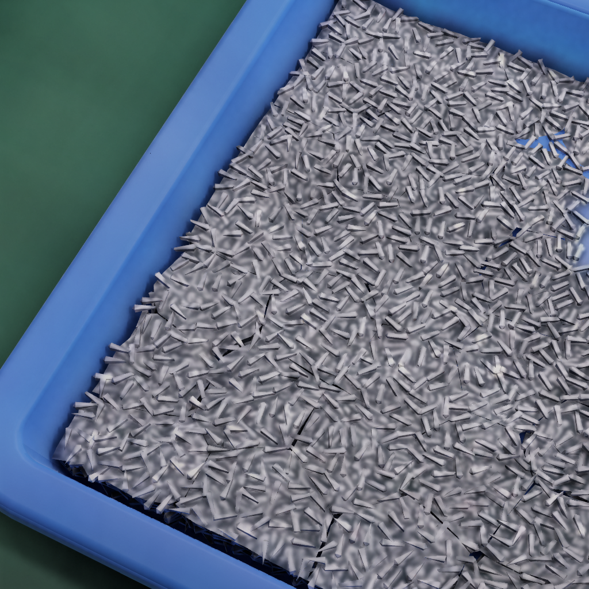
Distance of pixel 34,502 from the lens? Tell me briefly.
The camera is separated from pixel 34,502 by 26.7 centimeters.
Report the depth value at pixel 436,91. Tell me briefly.
The photo places pixel 436,91 at a depth of 35.5 centimeters.
closest to cam between pixel 20,118 and pixel 2,482? Use a full sentence.
Between pixel 20,118 and pixel 2,482, the one more in the foreground is pixel 2,482.
Guess how far pixel 322,285 is from the lens. Tell me briefly.
Pixel 322,285 has a depth from the camera of 31.8 centimeters.
